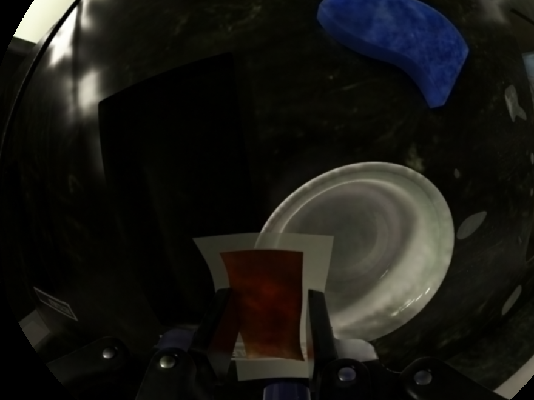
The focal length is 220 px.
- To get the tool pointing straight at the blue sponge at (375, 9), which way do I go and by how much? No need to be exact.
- right by 7 cm / up by 16 cm
